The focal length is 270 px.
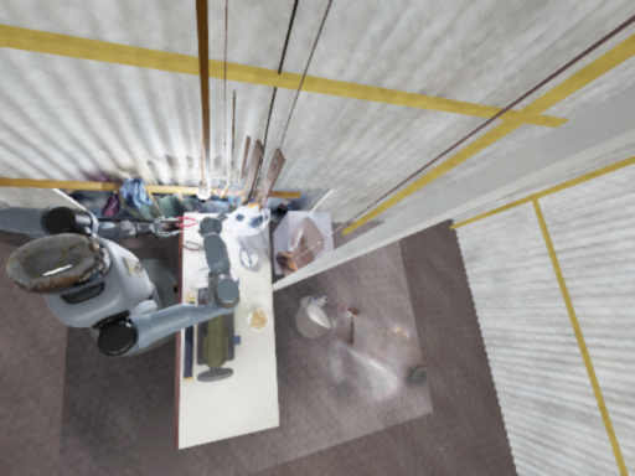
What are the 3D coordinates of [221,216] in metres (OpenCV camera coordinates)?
(-0.457, -0.103, 1.306)

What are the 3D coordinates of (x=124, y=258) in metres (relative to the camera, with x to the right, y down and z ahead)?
(-0.643, 0.068, 0.917)

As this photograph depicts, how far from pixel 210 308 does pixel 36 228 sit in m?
0.595

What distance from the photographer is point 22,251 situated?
0.587 m

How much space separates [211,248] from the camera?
3.704ft

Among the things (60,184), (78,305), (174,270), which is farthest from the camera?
(174,270)

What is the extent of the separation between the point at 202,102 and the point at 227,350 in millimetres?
1154

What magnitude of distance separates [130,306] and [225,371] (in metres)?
0.491

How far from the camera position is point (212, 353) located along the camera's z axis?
117.6 cm

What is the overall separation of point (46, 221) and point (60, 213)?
0.161 ft

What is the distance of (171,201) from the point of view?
1.513 metres

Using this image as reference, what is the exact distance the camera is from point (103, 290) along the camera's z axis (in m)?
0.827

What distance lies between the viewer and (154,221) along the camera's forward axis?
4.267 ft

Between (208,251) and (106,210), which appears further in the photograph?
(106,210)

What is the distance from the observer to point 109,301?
82.8 cm

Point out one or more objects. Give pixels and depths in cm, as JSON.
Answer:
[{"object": "white bag", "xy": [246, 227], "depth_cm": 144.3}, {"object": "sewing machine", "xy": [218, 339], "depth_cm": 120.0}, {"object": "brown bag", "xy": [285, 265], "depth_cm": 160.9}, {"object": "blue cloth", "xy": [134, 200], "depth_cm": 133.2}]

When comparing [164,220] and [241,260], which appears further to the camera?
[241,260]

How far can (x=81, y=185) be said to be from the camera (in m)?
1.238
